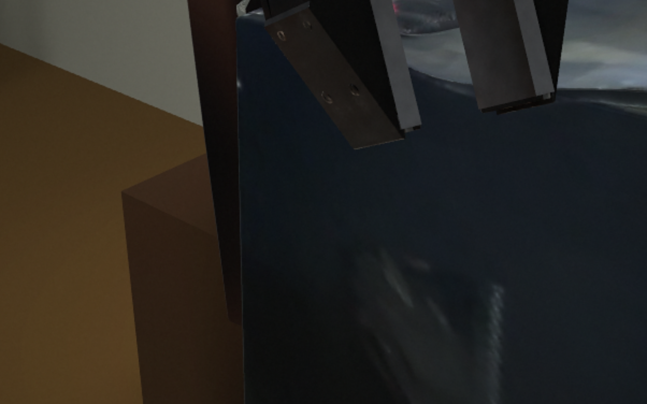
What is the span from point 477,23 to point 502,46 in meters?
0.012

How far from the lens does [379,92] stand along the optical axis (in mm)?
335

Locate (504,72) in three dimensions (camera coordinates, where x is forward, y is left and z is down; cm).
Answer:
(36.5, -4.8, -3.4)

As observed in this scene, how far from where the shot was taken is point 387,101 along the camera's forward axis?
336mm

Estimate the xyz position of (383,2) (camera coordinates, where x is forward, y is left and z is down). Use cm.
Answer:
(33.7, -1.5, -4.9)

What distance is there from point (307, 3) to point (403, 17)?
55.5 cm

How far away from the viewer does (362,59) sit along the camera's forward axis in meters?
0.334

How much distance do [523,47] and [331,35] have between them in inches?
2.19

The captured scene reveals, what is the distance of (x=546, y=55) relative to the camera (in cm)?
35.8

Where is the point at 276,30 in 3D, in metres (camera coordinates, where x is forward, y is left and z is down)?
(0.347, 0.012, -0.043)

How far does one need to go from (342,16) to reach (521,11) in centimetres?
5.2

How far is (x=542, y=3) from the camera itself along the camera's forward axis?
359 mm

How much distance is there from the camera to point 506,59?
363 millimetres

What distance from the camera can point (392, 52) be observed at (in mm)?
337

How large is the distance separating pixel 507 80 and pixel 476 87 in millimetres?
15

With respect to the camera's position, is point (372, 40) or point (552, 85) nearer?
point (372, 40)

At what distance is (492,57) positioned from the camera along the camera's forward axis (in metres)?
0.368

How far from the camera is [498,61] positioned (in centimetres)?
36.6

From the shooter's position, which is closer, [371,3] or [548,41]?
[371,3]

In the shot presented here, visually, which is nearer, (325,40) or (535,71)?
(325,40)
